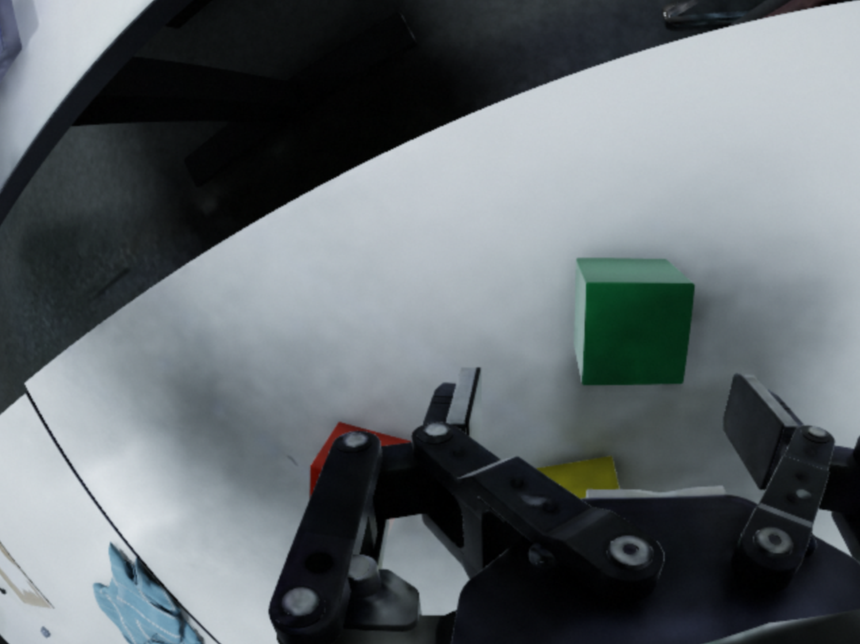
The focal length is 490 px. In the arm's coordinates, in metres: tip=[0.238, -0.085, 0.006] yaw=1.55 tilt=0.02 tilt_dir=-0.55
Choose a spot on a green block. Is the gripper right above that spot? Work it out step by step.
Green block: pixel (651, 324)
Going straight down, the gripper lands at: (589, 331)
Gap right in the image ≈ 0.028 m
Gap up in the image ≈ 0.004 m
Image right, in the arm's axes = (cos(yaw), sin(yaw)) = (cos(1.55), sin(1.55)) = (0.021, 1.000)
Image up, in the arm's axes = (-sin(yaw), cos(yaw)) = (-1.000, 0.021)
Move = gap right × image right + gap up × image up = 0.028 × (0.021, 1.000) + 0.004 × (-1.000, 0.021) = (-0.003, 0.028) m
Goal = tip + move = (0.238, -0.085) + (-0.003, 0.028) = (0.235, -0.057) m
Distance to move = √((-0.003)² + 0.028²) = 0.028 m
Lined up (within 0.02 m)? 0.028 ≥ 0.02, so no
